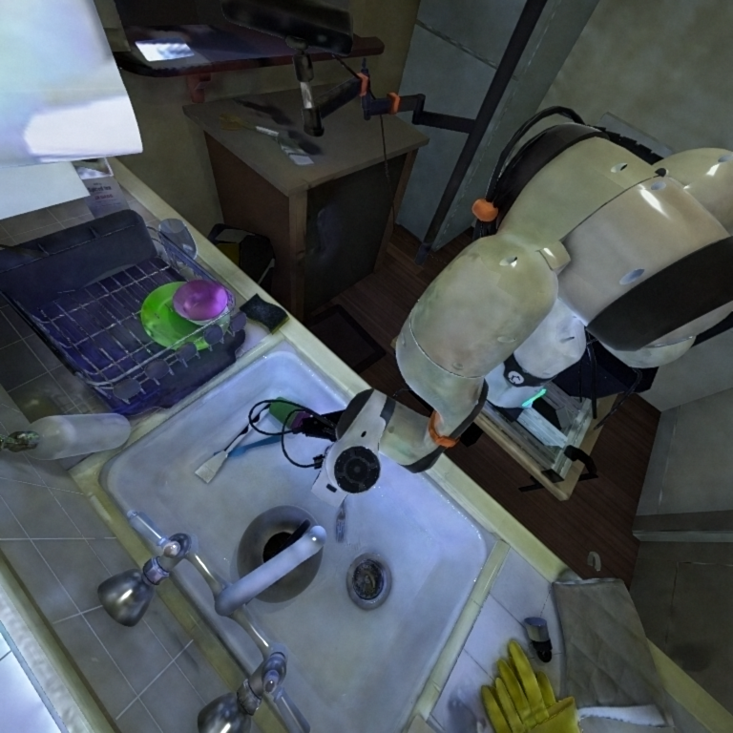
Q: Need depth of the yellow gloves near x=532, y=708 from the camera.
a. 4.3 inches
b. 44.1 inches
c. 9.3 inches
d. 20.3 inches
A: d
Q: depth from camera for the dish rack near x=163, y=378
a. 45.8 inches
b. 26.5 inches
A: b
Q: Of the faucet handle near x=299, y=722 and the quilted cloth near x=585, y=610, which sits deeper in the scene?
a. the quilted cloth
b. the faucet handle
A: a
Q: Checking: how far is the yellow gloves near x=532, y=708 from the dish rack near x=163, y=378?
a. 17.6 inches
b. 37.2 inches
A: b
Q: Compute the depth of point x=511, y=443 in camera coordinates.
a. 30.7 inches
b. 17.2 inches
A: a
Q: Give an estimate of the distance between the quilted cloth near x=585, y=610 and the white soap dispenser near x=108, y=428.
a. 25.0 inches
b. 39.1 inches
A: b
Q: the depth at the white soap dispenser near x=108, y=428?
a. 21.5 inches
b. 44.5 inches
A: a
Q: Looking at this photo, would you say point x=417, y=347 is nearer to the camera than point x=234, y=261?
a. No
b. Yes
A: b
